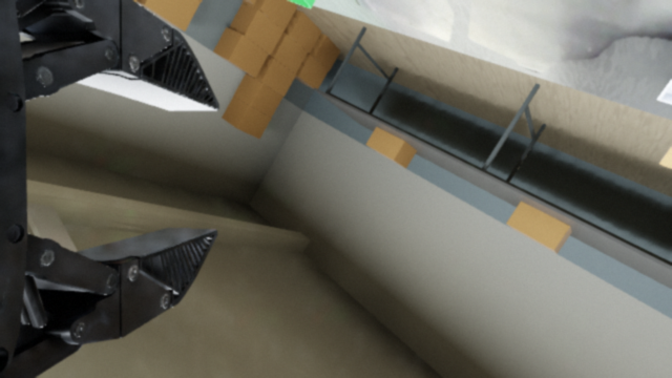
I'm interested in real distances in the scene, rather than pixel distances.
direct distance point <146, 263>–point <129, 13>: 8 cm.
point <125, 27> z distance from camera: 12 cm.
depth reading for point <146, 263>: 14 cm.
